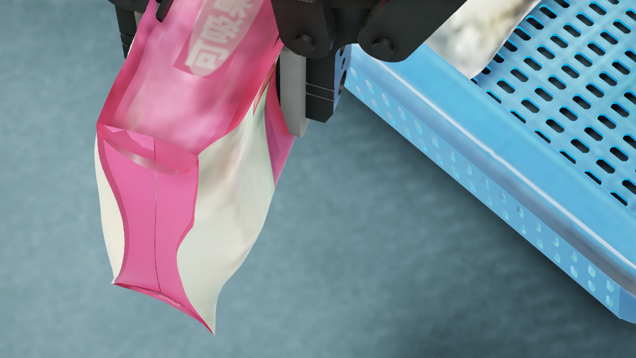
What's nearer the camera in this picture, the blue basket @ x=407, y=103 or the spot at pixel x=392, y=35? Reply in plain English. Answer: The nearer one is the spot at pixel x=392, y=35.
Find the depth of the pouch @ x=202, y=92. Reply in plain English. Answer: 37 centimetres from the camera.
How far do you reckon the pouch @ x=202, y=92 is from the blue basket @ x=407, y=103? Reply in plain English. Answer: Close to 13 centimetres.
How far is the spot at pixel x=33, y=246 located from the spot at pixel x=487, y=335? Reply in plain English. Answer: ~16 centimetres
